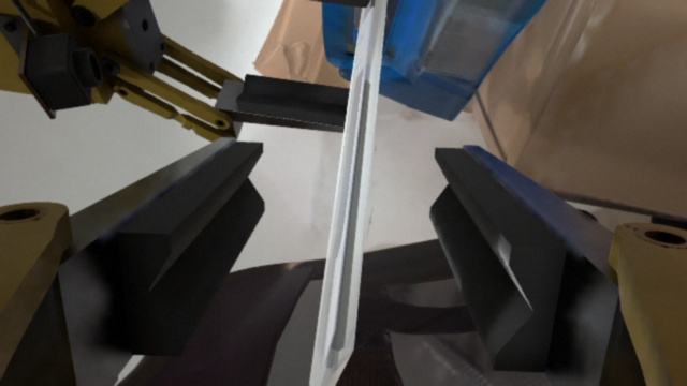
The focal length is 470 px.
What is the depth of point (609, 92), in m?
0.256
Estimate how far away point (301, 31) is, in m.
0.651
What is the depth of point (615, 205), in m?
0.299
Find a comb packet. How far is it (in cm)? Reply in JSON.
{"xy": [345, 221], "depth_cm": 13.3}
